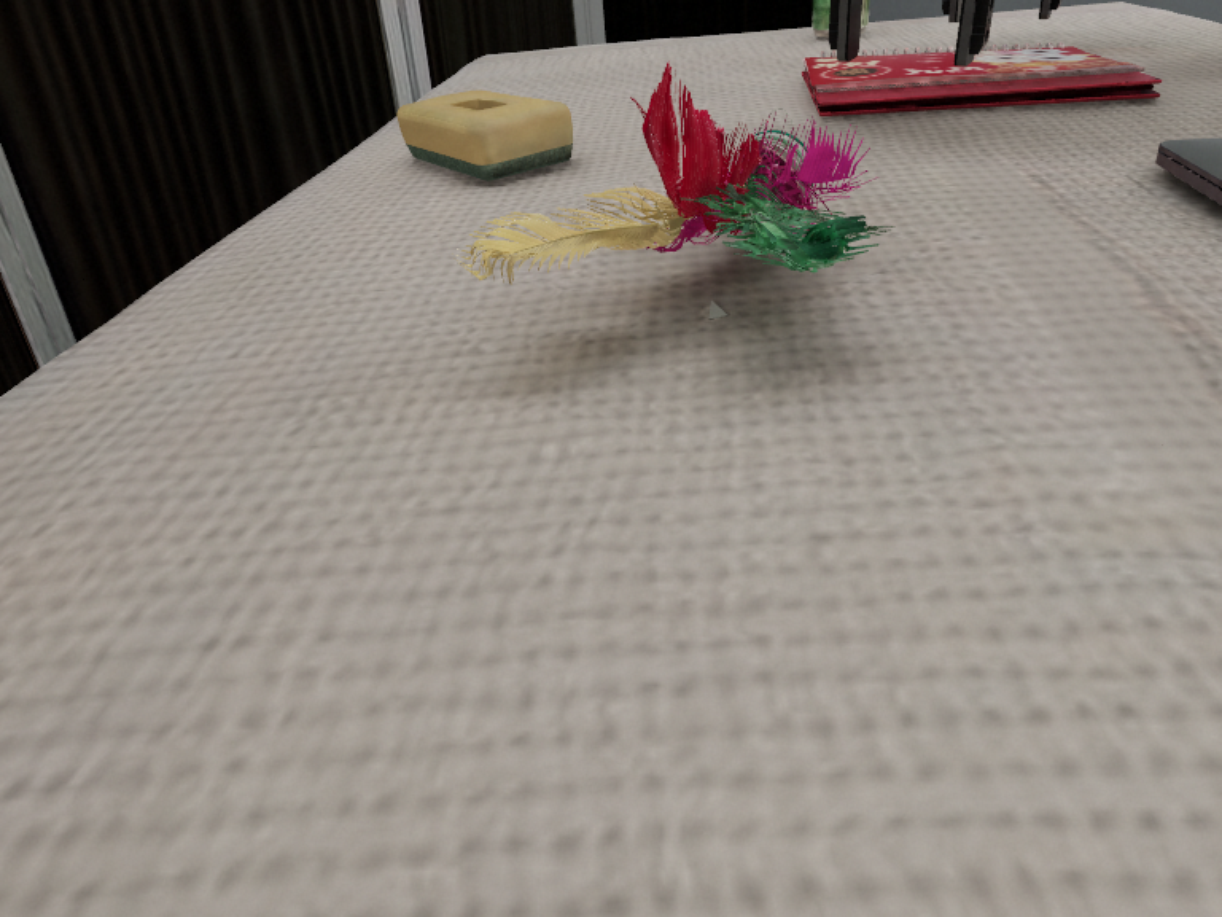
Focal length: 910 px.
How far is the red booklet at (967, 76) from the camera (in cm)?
57.2
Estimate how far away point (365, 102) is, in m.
1.06
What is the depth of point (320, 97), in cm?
99.5
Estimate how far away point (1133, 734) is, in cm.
16.1
